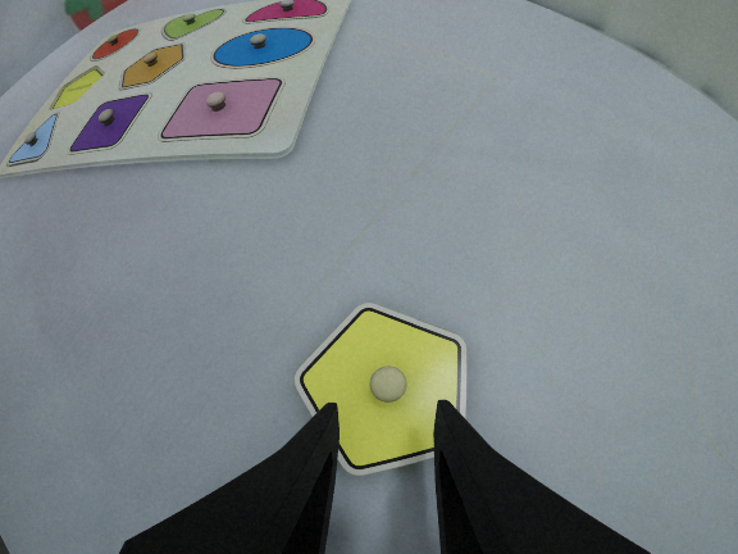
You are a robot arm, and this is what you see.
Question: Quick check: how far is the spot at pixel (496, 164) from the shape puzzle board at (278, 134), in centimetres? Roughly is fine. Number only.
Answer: 12

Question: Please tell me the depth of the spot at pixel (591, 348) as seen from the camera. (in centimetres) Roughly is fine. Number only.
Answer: 14

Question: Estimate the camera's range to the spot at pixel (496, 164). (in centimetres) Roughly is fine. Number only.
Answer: 19

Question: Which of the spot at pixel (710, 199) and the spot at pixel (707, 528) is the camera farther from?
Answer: spot at pixel (710, 199)

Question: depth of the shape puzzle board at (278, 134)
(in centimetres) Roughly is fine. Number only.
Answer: 20

